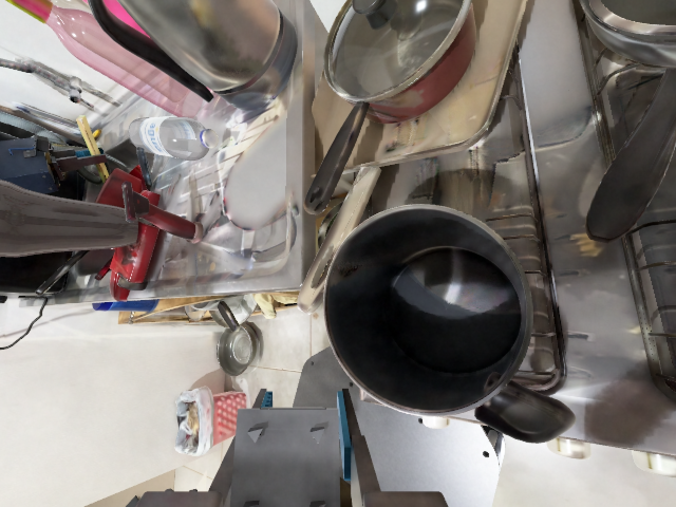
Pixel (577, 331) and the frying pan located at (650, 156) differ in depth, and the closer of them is the frying pan located at (650, 156).
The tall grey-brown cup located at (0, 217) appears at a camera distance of 38.3 cm.
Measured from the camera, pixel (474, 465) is 67.9 cm away.
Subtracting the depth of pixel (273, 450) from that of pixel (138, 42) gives 30.8 cm.
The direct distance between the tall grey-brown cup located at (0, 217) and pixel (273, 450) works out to 54.2 cm.
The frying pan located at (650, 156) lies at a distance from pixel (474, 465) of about 68.3 cm.
